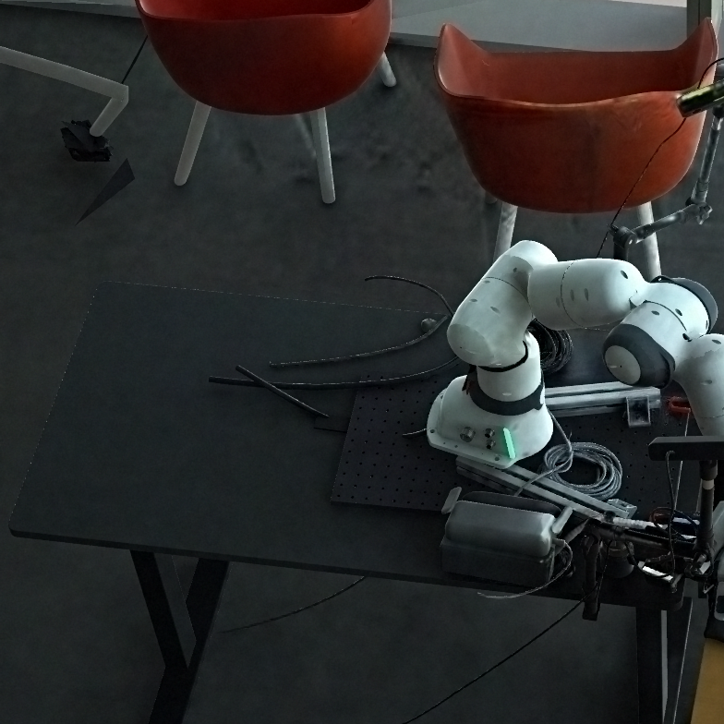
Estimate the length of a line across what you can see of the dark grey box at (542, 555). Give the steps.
True span ~ 16.0 cm
Edge pixels: (536, 590), (551, 503)
Span in the image = sqrt((551 - 536)**2 + (590 - 503)**2) = 88 px
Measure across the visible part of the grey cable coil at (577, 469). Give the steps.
True span ~ 14.7 cm
Edge pixels: (544, 457), (620, 486)
Span in the image = sqrt((620 - 544)**2 + (486 - 457)**2) = 81 px
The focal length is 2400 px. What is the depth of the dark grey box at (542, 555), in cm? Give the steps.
Depth = focal length * true span / span in the image = 2400 * 16.0 / 88 = 436.4 cm
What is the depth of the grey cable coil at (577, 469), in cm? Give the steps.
Depth = focal length * true span / span in the image = 2400 * 14.7 / 81 = 435.6 cm
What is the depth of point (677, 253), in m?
5.787
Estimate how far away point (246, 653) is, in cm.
515.5
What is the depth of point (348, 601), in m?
5.220
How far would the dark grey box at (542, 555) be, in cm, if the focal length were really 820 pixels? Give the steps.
Depth = focal length * true span / span in the image = 820 * 16.0 / 88 = 149.1 cm
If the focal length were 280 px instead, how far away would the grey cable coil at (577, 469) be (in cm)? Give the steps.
Depth = focal length * true span / span in the image = 280 * 14.7 / 81 = 50.8 cm
